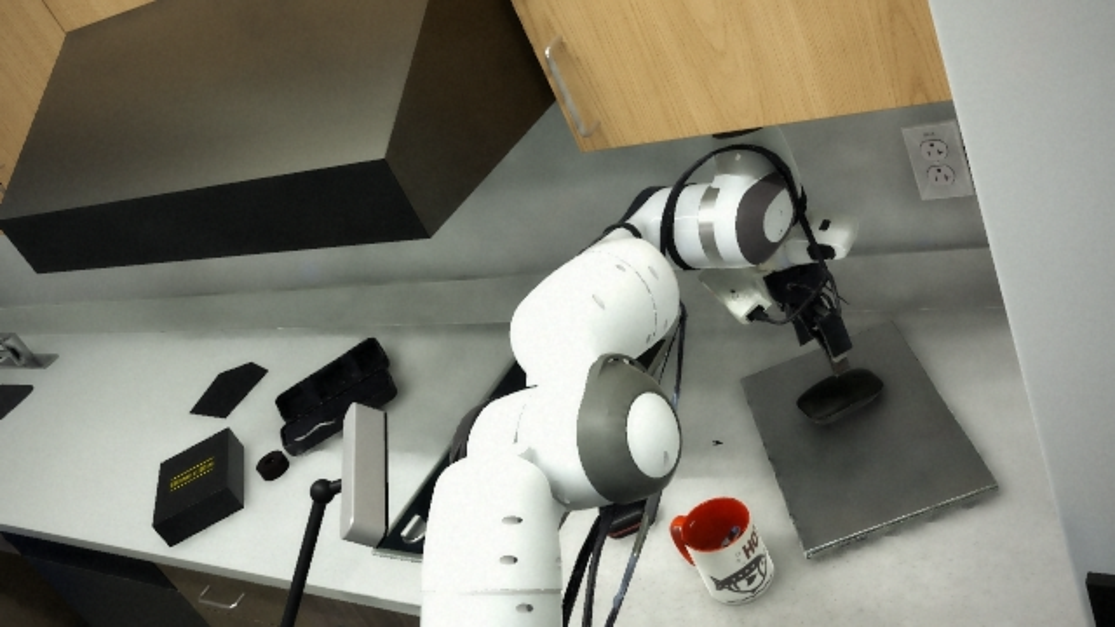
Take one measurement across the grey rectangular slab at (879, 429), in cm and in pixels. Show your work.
Physical size ≈ 23.1 cm
Opposite edges: (772, 470), (947, 404)
Size in the image = sqrt((947 - 772)^2 + (470 - 404)^2) = 187 px
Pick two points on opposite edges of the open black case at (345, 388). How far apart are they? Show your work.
Physical size ≈ 23.3 cm
Opposite edges: (280, 428), (389, 363)
Size in the image = sqrt((389 - 280)^2 + (428 - 363)^2) = 127 px
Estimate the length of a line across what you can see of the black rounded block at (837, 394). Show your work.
Physical size ≈ 11.1 cm
Opposite edges: (803, 414), (875, 374)
Size in the image = sqrt((875 - 803)^2 + (414 - 374)^2) = 82 px
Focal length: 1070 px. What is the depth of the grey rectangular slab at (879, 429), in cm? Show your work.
Distance = focal length * physical size / size in the image = 1070 * 23.1 / 187 = 132.2 cm
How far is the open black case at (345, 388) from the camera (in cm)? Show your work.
Distance = focal length * physical size / size in the image = 1070 * 23.3 / 127 = 196.3 cm
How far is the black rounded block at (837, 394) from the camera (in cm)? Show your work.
Distance = focal length * physical size / size in the image = 1070 * 11.1 / 82 = 144.8 cm
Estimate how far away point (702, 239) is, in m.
1.170
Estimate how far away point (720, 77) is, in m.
1.048
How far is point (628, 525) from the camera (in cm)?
139.9
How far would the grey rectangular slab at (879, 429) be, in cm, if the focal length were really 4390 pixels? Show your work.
Distance = focal length * physical size / size in the image = 4390 * 23.1 / 187 = 542.3 cm
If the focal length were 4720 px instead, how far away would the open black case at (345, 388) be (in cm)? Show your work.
Distance = focal length * physical size / size in the image = 4720 * 23.3 / 127 = 866.0 cm
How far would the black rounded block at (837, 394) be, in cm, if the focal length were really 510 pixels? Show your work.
Distance = focal length * physical size / size in the image = 510 * 11.1 / 82 = 69.0 cm
